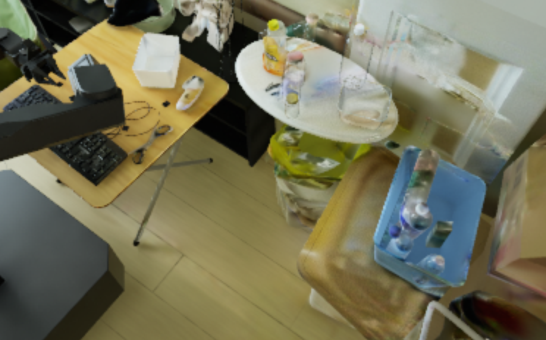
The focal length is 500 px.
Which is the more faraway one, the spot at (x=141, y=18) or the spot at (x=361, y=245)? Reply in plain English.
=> That would be the spot at (x=141, y=18).
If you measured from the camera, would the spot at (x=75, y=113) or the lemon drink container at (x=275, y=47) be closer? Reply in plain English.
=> Pretty sure it's the spot at (x=75, y=113).
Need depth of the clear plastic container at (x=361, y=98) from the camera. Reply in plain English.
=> Looks like 1.44 m.
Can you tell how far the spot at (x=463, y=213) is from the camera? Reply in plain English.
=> Somewhere near 1.55 m.
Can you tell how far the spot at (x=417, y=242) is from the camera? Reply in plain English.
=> 1.59 m, roughly.
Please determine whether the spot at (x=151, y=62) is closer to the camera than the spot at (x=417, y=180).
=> No
